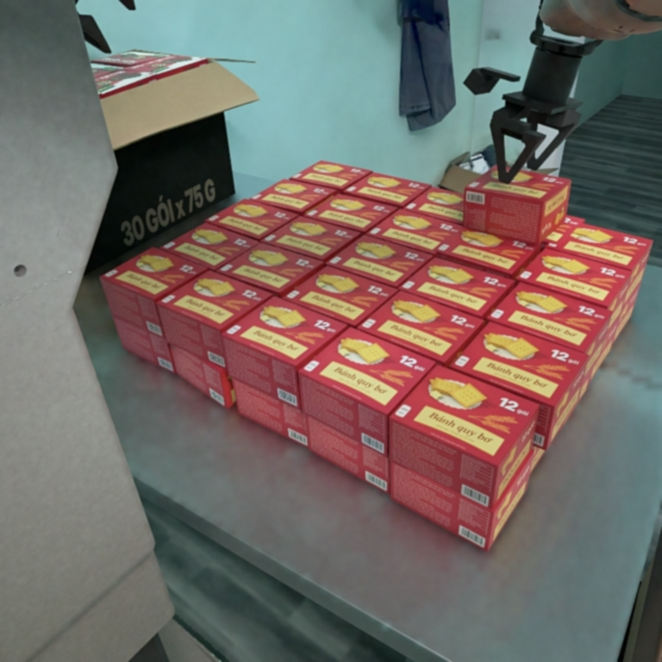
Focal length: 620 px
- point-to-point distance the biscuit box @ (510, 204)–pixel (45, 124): 596 millimetres
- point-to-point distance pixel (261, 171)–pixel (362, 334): 1237 millimetres
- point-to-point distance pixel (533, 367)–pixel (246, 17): 1325 millimetres
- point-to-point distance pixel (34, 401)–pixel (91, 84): 206 millimetres
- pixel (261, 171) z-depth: 1796 millimetres
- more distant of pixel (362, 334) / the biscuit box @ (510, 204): the biscuit box @ (510, 204)
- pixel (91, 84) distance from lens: 370 millimetres
